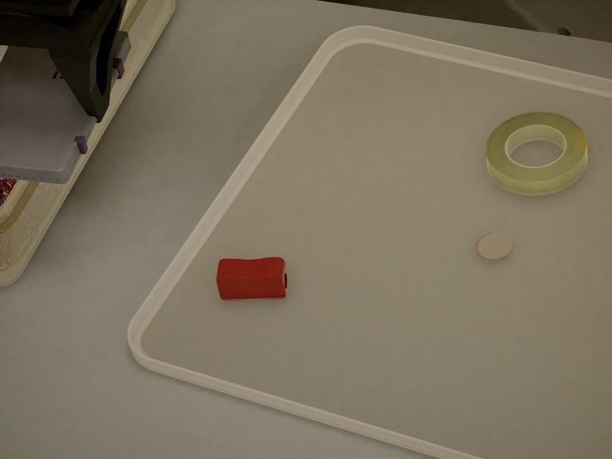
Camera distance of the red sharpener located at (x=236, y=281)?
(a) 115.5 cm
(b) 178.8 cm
a
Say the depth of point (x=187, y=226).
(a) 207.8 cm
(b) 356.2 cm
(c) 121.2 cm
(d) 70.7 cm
c
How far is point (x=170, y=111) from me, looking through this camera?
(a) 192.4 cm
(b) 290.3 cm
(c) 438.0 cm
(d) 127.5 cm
d
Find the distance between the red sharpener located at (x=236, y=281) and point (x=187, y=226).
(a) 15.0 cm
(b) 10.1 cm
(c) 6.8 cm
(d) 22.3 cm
c
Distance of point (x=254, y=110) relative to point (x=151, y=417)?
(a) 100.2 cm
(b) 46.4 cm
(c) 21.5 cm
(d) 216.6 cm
c
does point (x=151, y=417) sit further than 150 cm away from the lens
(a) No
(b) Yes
a
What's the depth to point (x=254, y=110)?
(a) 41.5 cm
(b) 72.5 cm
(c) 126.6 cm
c
